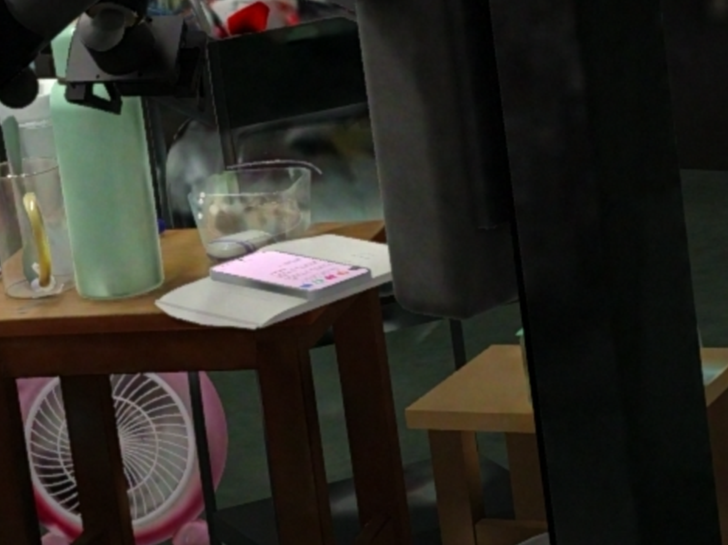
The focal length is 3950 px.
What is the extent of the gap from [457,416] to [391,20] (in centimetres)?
71.6

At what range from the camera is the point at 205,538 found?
433.3 cm

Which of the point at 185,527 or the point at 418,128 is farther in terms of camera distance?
the point at 185,527

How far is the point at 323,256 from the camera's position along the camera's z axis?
143.37 inches

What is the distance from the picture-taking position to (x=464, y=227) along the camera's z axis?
3235 millimetres

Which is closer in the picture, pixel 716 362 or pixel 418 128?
pixel 418 128

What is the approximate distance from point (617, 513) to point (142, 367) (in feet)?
1.875

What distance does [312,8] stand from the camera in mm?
3952

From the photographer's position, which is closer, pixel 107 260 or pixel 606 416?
pixel 606 416

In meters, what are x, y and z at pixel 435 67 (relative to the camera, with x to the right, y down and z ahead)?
(0.058, -0.166, 3.197)

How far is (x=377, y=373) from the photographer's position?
3.793 meters

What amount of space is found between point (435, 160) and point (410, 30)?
0.110 metres

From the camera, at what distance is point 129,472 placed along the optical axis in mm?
4341

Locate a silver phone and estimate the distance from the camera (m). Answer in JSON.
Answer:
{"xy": [339, 277], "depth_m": 3.543}

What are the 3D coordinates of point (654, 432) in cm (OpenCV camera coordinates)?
(23.7, 13.0, 322.0)

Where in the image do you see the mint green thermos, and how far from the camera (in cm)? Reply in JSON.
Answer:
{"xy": [121, 225], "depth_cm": 361.3}

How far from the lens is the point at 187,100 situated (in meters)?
3.479

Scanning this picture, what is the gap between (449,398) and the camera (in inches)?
152.41

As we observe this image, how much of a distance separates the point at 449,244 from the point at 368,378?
0.577m
